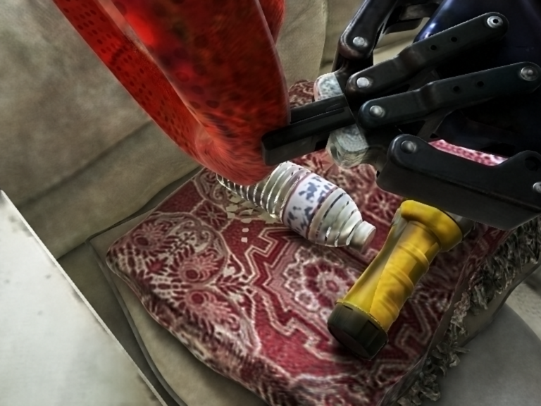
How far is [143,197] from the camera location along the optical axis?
649mm

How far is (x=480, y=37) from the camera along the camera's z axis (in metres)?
0.192

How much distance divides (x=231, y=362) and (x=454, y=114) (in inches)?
13.49

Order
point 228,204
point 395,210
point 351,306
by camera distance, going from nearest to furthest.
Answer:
point 351,306
point 395,210
point 228,204

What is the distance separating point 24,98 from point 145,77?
0.565ft

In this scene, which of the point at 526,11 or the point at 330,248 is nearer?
the point at 526,11

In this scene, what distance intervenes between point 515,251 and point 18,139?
21.90 inches

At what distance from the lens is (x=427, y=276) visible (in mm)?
522

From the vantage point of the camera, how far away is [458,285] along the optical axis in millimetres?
531

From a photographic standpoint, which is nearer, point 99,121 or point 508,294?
point 99,121

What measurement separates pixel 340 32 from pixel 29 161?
0.575 m

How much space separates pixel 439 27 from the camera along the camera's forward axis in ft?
0.664

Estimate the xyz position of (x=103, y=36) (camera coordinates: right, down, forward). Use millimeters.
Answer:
(-120, -120, 332)

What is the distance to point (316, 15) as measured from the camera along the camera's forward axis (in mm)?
745

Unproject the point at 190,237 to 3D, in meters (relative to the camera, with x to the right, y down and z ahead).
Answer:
(-0.093, 0.040, 0.544)

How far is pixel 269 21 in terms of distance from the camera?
195mm

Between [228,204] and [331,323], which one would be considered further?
[228,204]

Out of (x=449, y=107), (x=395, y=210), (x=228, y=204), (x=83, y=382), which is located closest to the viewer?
(x=449, y=107)

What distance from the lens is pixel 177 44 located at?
0.143 meters

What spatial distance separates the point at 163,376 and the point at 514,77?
440 mm

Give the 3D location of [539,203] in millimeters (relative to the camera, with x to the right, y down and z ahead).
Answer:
(95, 0, 175)

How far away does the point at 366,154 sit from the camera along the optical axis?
19.2 cm

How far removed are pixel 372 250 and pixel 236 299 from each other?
0.168 m
